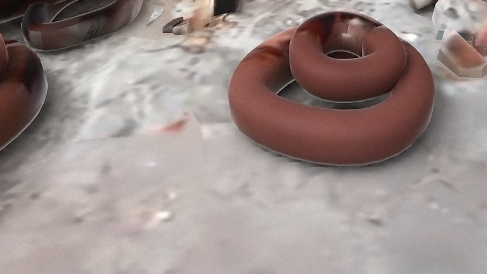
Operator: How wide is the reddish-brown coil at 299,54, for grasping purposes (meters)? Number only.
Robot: 0.046
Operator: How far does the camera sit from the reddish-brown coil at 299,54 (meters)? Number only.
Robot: 0.172
